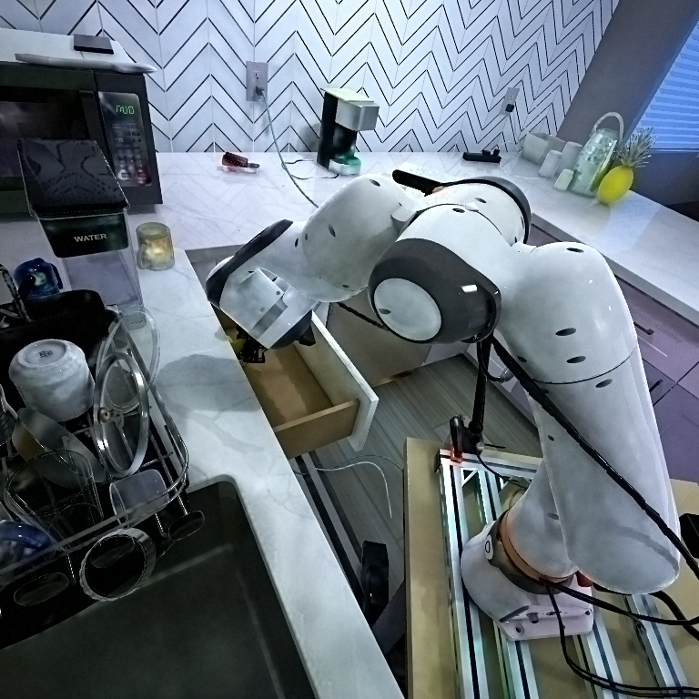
Prompt: Depth to the coffee maker at (337, 132), please. Give it in cm. Answer in a sentence.
Response: Seen from the camera, the coffee maker at (337, 132) lies at a depth of 152.7 cm.

Prompt: In this picture, how far from the camera is the cup at (62, 375) in cm? Answer in a sentence.
Response: The camera's distance to the cup at (62, 375) comes out to 51.2 cm.

Prompt: From the camera's point of view, is the water container lid at (67, 176) or the spot at (412, 287) farther away? Answer in a sentence.
Response: Of the spot at (412, 287) and the water container lid at (67, 176), the camera is farther from the water container lid at (67, 176).

Prompt: Need depth of the pale green container at (602, 139) from the camera. Give it in cm. Answer in a sentence.
Response: Seen from the camera, the pale green container at (602, 139) lies at a depth of 180.3 cm.

Prompt: Estimate the distance between the camera and the glass pot lid at (126, 450). Give it in cm. Answer in a sentence.
Response: Relative to the camera, the glass pot lid at (126, 450) sits at a depth of 49.1 cm.

Prompt: how much further is the spot at (197, 592) than the spot at (614, 527) from the cam
Give it in cm. Answer in a sentence.
Response: Subtracting the depth of the spot at (614, 527) from that of the spot at (197, 592) gives 30.3 cm.

